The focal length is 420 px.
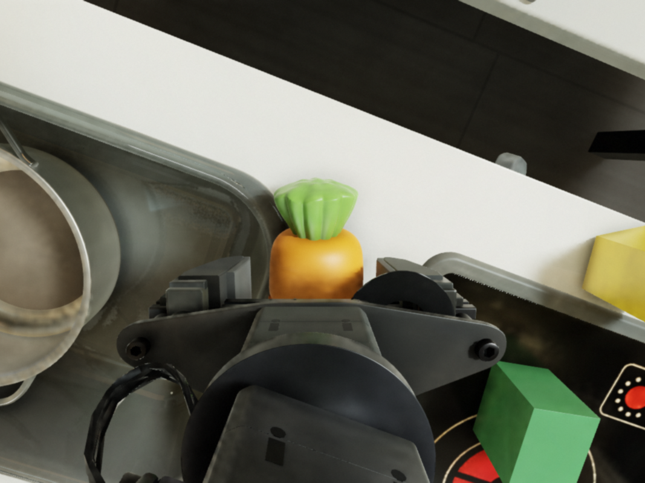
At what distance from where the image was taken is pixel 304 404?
0.060 metres

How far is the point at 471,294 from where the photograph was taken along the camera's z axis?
188mm

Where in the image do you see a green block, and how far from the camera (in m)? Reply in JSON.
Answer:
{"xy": [520, 439], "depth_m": 0.165}

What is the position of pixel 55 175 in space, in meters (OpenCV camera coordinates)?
(-0.128, -0.032, 0.200)

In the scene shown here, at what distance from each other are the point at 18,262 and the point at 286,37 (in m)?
0.566

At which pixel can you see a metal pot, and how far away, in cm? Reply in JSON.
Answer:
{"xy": [19, 223], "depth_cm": 23.6}

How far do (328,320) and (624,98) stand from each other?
83.4 cm

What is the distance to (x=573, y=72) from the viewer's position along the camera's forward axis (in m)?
0.701

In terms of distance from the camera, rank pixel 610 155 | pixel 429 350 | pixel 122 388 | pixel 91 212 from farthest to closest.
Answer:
pixel 610 155 > pixel 91 212 > pixel 429 350 > pixel 122 388

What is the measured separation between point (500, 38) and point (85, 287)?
723 mm

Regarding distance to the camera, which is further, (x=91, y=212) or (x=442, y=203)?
(x=91, y=212)

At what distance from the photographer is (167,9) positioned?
26.12 inches

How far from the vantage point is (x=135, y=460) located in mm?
221

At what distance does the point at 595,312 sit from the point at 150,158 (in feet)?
0.672

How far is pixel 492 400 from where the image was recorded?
0.621 feet

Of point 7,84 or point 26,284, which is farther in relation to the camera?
point 26,284

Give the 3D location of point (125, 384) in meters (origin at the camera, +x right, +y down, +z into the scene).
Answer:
(-0.041, 0.030, 0.087)

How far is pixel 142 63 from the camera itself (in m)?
0.166

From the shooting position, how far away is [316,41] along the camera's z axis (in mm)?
680
